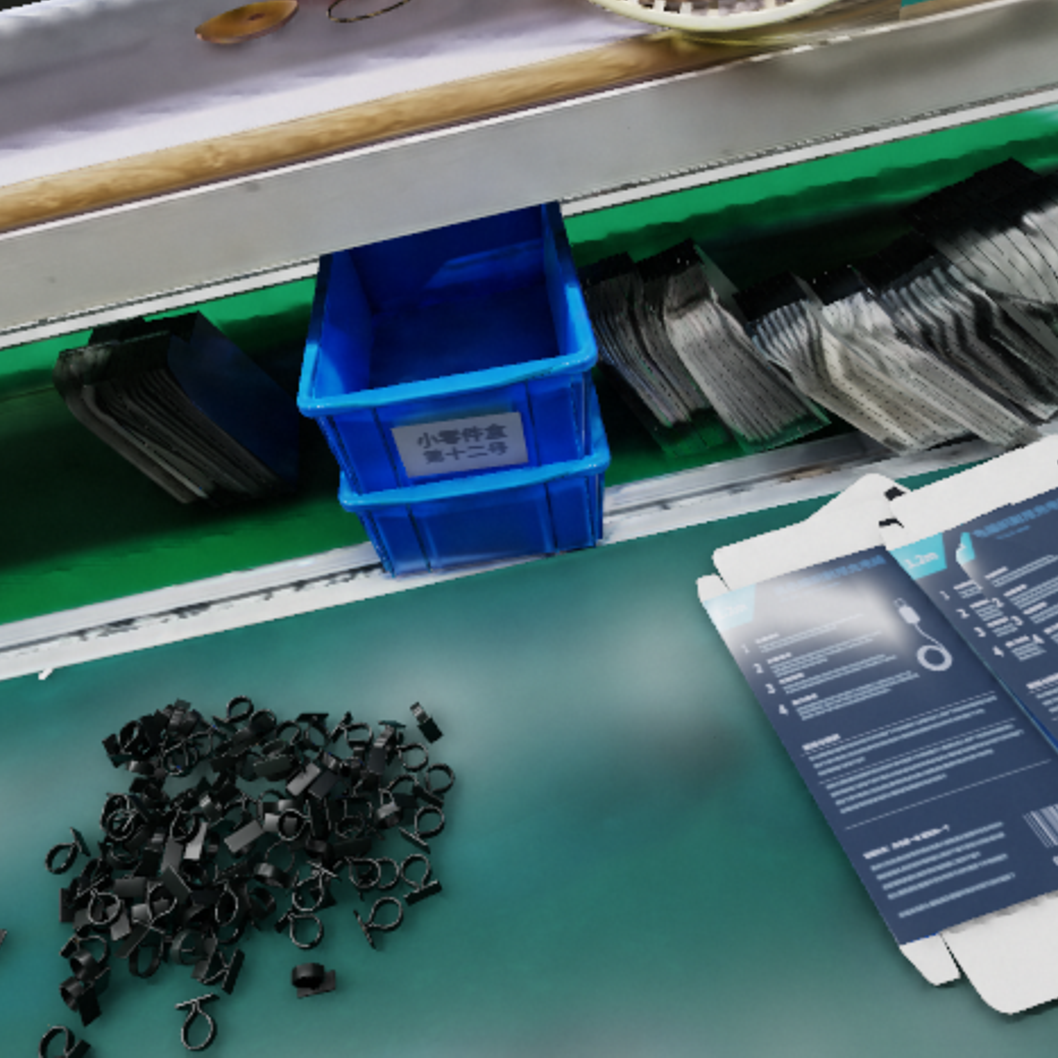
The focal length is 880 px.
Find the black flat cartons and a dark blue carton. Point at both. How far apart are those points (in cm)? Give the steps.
Black flat cartons: pixel (171, 379), depth: about 47.0 cm
Dark blue carton: pixel (794, 612), depth: about 40.6 cm
Gap across the image: about 33.0 cm
Depth gap = 47.0 - 40.6 = 6.4 cm
Distance = sqrt(gap across the image^2 + depth gap^2) = sqrt(33.0^2 + 6.4^2) = 33.6 cm
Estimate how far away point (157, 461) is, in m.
0.504
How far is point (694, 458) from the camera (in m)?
0.503
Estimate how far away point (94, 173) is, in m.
0.342
